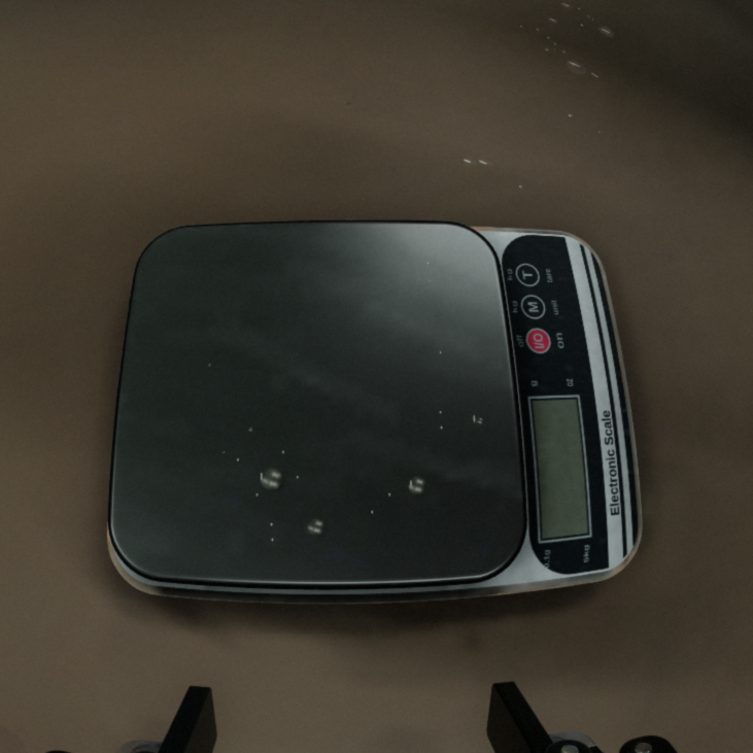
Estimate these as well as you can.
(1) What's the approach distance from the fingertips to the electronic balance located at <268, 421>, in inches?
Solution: 0.8 inches
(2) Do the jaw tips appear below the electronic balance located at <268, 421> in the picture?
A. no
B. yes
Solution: B
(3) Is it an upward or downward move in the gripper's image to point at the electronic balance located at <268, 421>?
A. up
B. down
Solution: A
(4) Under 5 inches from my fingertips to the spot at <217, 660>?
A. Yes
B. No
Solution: A
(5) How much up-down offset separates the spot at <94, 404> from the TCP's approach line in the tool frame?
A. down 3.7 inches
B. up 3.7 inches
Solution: B
